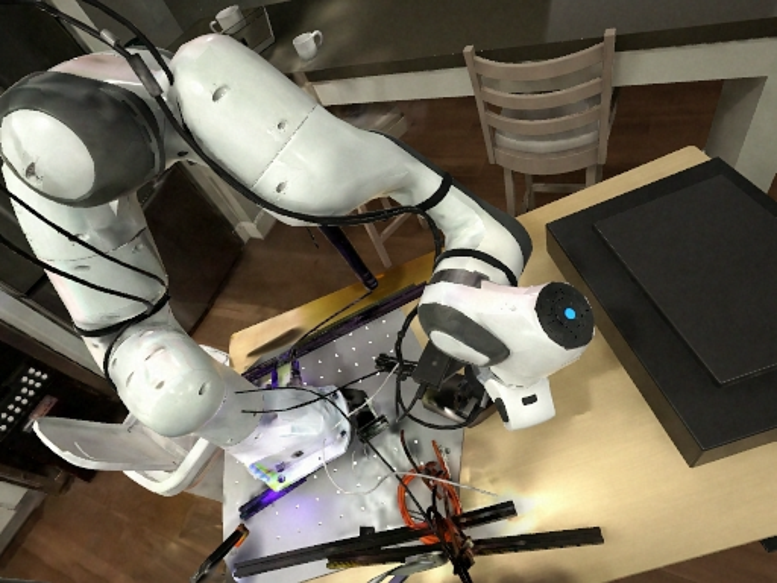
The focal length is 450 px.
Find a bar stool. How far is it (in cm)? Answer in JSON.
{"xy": [554, 116], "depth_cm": 139.2}
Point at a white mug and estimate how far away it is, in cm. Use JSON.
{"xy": [308, 53], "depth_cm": 149.6}
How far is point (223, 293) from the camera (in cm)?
236.6
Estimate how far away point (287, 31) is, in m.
1.751
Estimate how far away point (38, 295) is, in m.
1.630
